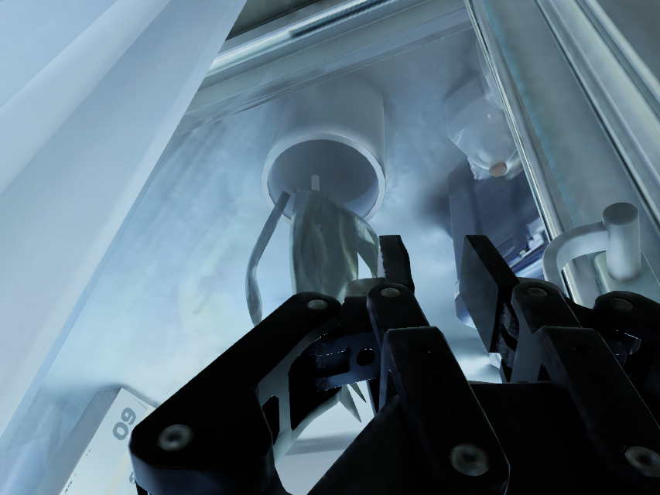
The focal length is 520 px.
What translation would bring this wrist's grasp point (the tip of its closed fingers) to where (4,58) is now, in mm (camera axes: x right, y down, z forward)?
(-339, -182, 312)

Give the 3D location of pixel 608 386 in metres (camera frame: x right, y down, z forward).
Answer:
(0.049, 0.024, 0.090)

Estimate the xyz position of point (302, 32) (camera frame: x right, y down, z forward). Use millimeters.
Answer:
(-57, -441, 1063)

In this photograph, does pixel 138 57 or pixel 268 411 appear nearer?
pixel 268 411

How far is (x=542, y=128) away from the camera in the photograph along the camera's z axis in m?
0.511

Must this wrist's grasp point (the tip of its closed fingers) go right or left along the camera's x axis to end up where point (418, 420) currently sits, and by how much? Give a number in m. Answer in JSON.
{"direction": "left", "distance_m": 0.019}

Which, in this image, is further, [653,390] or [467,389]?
[653,390]

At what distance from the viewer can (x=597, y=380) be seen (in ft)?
0.306

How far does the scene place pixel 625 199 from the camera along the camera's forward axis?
40.8cm

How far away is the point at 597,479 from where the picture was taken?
0.254 feet

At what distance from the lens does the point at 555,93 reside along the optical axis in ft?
1.776

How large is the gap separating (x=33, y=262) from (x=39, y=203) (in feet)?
0.193

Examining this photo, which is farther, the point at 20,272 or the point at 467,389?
the point at 20,272

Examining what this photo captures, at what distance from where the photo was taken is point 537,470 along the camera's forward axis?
0.266ft

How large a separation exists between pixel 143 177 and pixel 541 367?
1.555 feet

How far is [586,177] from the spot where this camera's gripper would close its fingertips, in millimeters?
332

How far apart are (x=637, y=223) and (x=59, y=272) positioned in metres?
0.409

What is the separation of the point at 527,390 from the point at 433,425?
0.028m

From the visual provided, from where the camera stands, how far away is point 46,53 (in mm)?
522

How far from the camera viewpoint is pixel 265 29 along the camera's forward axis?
1.127 meters

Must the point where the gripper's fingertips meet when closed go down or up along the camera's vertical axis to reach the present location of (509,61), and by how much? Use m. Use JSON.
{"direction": "up", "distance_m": 0.231}

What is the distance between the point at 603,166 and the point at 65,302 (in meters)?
0.451

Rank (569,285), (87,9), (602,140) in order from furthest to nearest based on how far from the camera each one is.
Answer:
(87,9) > (602,140) > (569,285)

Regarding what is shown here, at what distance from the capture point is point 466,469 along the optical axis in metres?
0.073

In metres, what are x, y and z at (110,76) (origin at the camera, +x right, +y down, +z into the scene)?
(-0.238, -0.185, 0.561)

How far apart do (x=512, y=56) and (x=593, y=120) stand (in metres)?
0.181

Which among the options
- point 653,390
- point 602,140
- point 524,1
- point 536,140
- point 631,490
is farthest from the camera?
point 524,1
